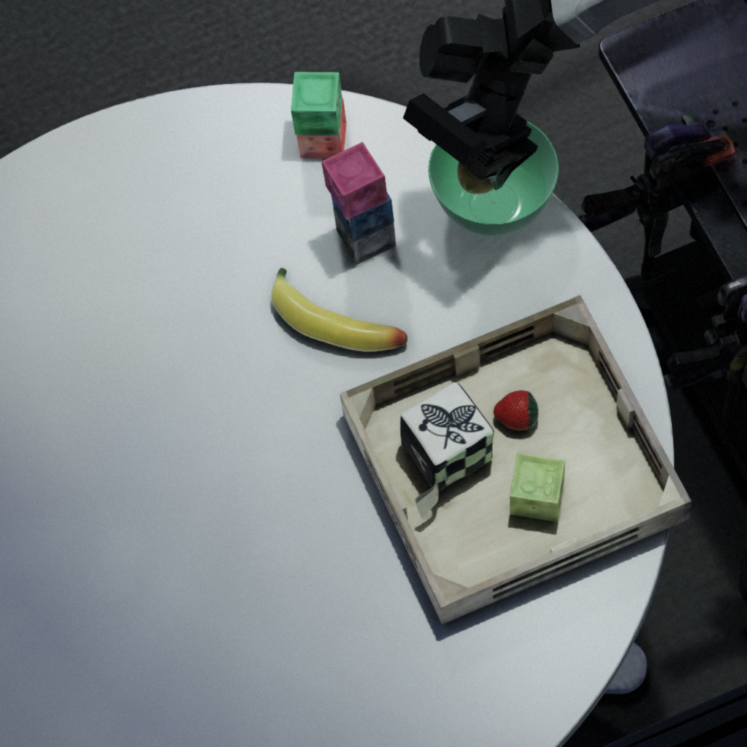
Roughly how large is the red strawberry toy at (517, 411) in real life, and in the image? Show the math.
True size ≈ 4.5 cm
Edge pixels: (504, 425), (533, 396)
Size in the image = √((533 - 504)² + (425 - 396)²) = 41 px
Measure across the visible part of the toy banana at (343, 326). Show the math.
True size ≈ 15.4 cm
Edge pixels: (271, 289), (386, 349)
Size in the image = √((386 - 271)² + (349 - 289)²) = 130 px
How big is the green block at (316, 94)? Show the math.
True size ≈ 7.5 cm
Edge pixels: (316, 72), (316, 134)
Size in the image = 134 - 72 = 62 px
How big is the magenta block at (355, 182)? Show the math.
True size ≈ 7.5 cm
Edge pixels: (340, 151), (369, 209)
Size in the image = √((369 - 340)² + (209 - 151)²) = 65 px
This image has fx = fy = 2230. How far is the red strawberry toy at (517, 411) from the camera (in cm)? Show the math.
Distance from the camera = focal length · true size / size in the image = 2230 · 4.5 / 41 = 244.8 cm
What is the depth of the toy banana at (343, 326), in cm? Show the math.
Distance from the camera = focal length · true size / size in the image = 2230 · 15.4 / 130 = 264.2 cm
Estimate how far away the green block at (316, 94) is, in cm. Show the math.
Distance from the camera = focal length · true size / size in the image = 2230 · 7.5 / 62 = 269.8 cm
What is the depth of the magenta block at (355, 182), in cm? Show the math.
Distance from the camera = focal length · true size / size in the image = 2230 · 7.5 / 65 = 257.3 cm
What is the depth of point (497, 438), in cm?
252.2
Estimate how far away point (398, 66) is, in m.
3.640
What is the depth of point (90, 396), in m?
2.586
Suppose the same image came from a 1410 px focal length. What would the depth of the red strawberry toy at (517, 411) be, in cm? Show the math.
Distance from the camera = focal length · true size / size in the image = 1410 · 4.5 / 41 = 154.8 cm
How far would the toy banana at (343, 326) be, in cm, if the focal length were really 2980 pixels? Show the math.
Distance from the camera = focal length · true size / size in the image = 2980 · 15.4 / 130 = 353.0 cm
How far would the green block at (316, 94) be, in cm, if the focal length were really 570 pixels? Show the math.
Distance from the camera = focal length · true size / size in the image = 570 · 7.5 / 62 = 69.0 cm
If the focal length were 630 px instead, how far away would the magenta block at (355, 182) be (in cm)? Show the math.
Distance from the camera = focal length · true size / size in the image = 630 · 7.5 / 65 = 72.7 cm
